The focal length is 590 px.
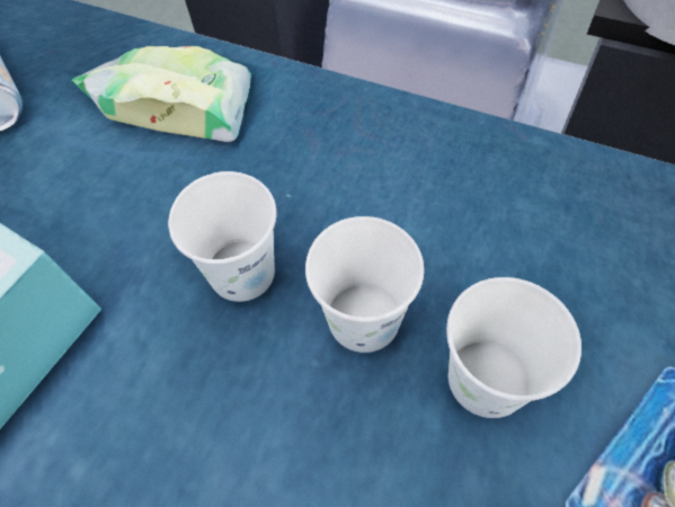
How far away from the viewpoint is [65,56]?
0.595m

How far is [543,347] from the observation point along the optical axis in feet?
1.232

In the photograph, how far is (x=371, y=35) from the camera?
2.312 feet

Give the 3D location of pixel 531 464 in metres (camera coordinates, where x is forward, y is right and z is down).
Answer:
(0.382, 0.120, 0.131)

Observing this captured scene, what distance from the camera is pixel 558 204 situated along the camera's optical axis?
18.71 inches

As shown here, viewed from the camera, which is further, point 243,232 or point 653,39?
point 653,39

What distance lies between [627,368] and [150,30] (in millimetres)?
539

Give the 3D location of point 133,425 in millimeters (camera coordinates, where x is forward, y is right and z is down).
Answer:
(404, -140, 118)

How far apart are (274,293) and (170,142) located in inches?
7.34

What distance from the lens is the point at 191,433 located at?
399 mm

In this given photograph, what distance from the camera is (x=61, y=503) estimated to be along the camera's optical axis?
14.99 inches

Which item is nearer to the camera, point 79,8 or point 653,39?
point 653,39

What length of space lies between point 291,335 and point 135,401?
118mm

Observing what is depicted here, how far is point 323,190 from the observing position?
1.618 feet

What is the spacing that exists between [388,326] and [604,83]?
38.7 centimetres

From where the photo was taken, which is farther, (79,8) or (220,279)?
(79,8)

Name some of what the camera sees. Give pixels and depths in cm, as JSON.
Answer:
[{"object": "paper cup", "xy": [533, 335], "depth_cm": 38.1}]

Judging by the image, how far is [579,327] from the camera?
42.5cm
